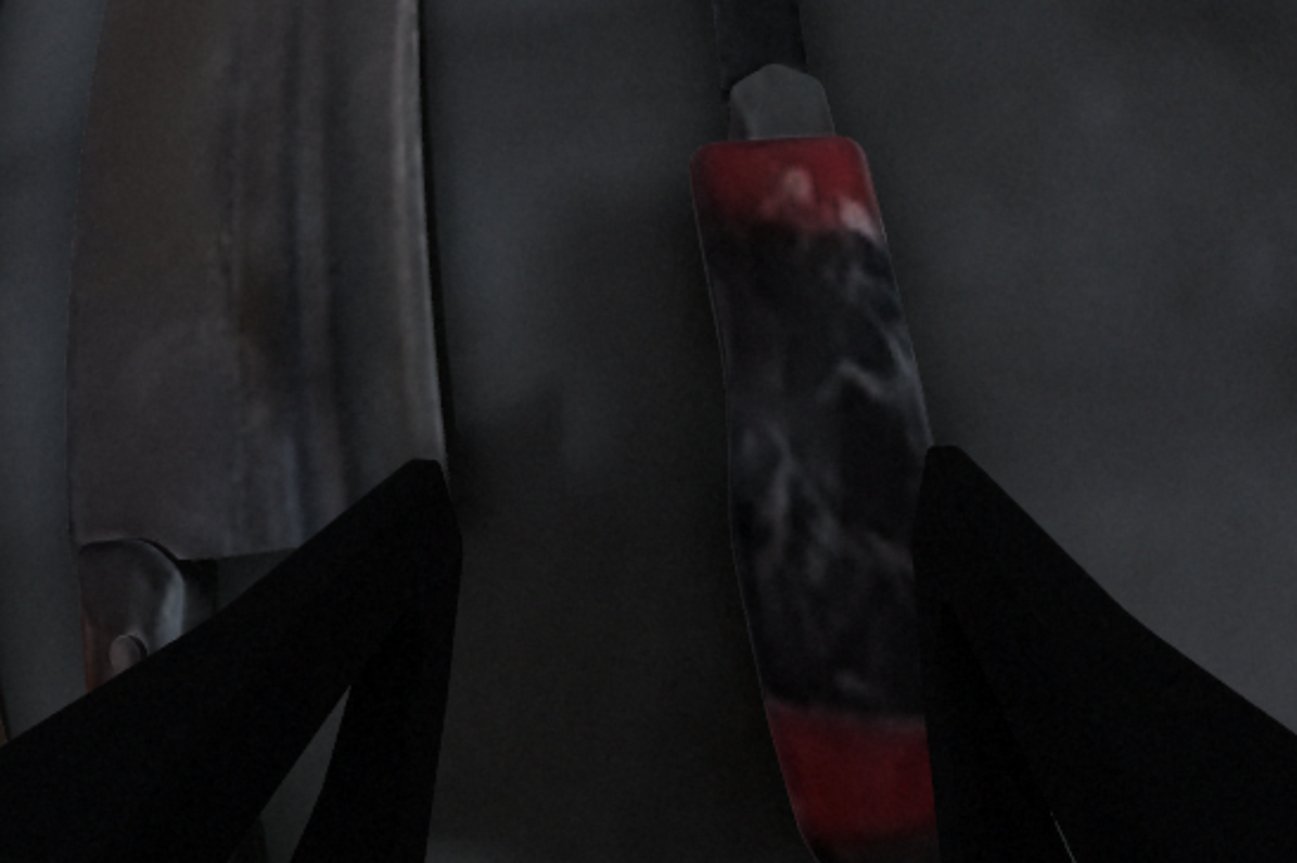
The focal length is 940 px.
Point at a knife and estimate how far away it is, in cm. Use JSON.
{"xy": [809, 190], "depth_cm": 17.1}
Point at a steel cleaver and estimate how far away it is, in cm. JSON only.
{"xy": [193, 425], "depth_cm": 17.0}
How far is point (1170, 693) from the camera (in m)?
0.047
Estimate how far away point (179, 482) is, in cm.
16.7
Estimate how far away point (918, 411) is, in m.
0.162
